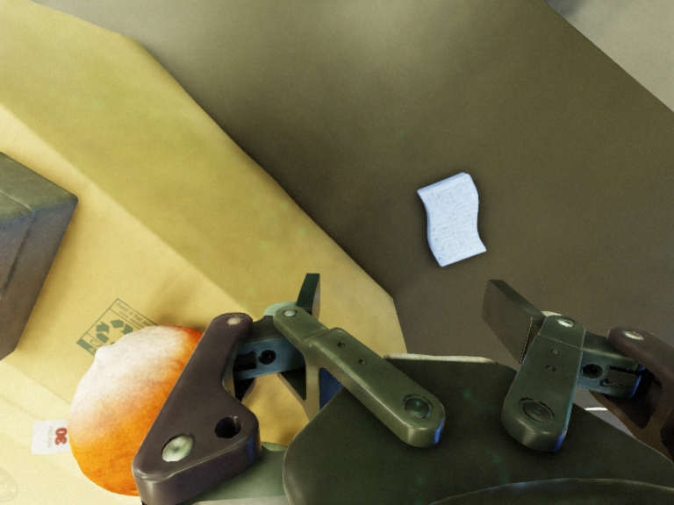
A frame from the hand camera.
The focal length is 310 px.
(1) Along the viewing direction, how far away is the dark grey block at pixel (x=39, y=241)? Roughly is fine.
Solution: Around 16 centimeters
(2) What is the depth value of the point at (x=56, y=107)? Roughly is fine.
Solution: Around 18 centimeters
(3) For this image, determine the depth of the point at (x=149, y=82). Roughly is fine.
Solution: Around 32 centimeters
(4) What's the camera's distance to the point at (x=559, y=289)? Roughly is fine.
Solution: Around 47 centimeters
